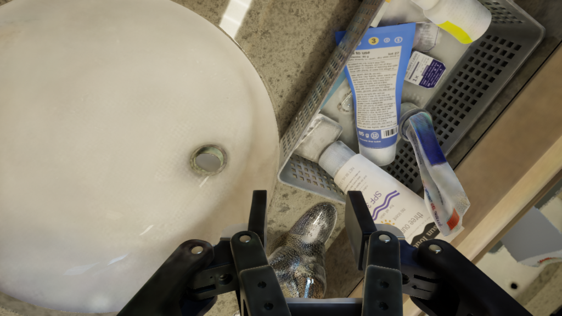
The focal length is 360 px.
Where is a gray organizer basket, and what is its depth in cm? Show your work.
Position in the image: (507, 30)
Opposite edges: (436, 44), (498, 94)
Span in the image = sqrt((498 - 436)^2 + (94 - 44)^2) = 80 px
Actual span ≈ 7.7 cm
Depth = focal length * actual span / span in the image = 360 * 7.7 / 80 = 34.6 cm
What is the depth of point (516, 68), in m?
0.328
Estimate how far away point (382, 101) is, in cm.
35.7
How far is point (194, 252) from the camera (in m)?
0.138
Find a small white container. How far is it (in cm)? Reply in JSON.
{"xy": [456, 18], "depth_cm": 30.3}
